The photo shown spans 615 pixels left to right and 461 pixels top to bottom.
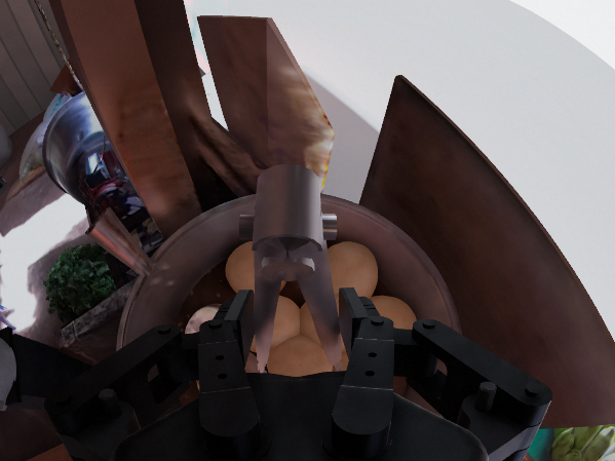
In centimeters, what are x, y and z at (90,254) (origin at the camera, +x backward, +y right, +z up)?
(-104.7, -83.6, -9.4)

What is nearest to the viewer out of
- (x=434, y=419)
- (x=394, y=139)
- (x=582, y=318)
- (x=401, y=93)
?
(x=434, y=419)

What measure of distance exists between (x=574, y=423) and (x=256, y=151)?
54.3 centimetres

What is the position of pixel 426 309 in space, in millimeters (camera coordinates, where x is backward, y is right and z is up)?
(-356, 141, -94)

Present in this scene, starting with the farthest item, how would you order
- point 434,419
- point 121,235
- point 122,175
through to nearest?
point 122,175, point 121,235, point 434,419

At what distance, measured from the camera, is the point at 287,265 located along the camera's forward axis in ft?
0.186

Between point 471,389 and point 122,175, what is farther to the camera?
point 122,175

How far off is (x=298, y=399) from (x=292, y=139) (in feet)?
1.139

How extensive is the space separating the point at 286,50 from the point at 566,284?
0.331 meters

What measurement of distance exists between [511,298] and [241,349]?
0.317 m

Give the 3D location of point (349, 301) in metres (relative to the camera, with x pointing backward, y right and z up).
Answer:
(-0.135, 0.018, -0.030)

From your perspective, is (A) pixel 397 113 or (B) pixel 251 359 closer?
(B) pixel 251 359

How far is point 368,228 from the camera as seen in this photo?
396mm

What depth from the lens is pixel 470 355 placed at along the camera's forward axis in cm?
8.5

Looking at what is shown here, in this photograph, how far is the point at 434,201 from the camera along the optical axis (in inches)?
14.97

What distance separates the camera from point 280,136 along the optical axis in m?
0.377

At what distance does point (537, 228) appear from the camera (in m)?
0.248

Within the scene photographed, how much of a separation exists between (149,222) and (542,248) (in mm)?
1264

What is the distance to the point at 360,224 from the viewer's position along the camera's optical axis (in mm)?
399

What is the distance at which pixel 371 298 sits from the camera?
1.235 ft

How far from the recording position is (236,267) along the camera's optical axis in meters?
0.377

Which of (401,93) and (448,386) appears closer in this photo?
(448,386)

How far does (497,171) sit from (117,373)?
1.072ft
